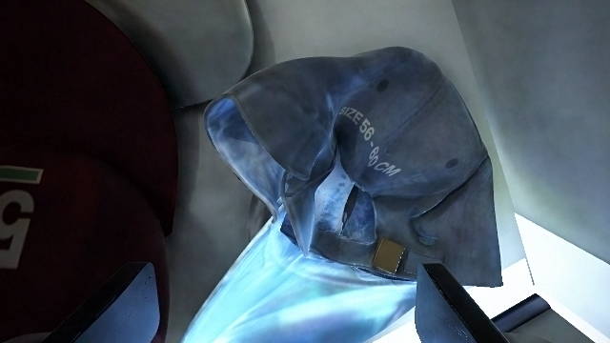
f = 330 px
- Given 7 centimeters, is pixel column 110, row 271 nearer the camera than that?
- no
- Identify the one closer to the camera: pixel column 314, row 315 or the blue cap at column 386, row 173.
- Looks like the blue cap at column 386, row 173.
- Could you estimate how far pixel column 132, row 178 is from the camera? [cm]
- 19.3 centimeters.
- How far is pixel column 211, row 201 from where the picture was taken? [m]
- I'd estimate 0.223 meters.
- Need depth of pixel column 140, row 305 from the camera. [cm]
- That's 8.8 centimeters.
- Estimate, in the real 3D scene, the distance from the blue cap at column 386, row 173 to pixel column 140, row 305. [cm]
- Just about 15.5 centimeters.
